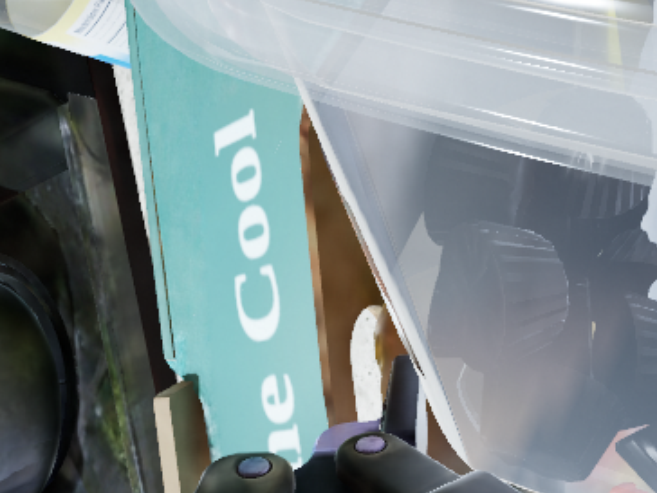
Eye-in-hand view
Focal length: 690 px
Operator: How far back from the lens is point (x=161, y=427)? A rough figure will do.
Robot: 17 centimetres
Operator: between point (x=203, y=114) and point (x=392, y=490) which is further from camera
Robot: point (x=203, y=114)
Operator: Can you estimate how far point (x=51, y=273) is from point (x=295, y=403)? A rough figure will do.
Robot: 51 centimetres
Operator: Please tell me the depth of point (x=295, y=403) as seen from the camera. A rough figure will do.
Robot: 16 centimetres
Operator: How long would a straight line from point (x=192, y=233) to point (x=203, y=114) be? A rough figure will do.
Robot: 3 centimetres
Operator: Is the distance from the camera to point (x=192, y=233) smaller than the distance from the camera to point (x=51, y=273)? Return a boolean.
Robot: true
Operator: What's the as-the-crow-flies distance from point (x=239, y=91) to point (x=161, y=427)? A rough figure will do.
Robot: 8 centimetres
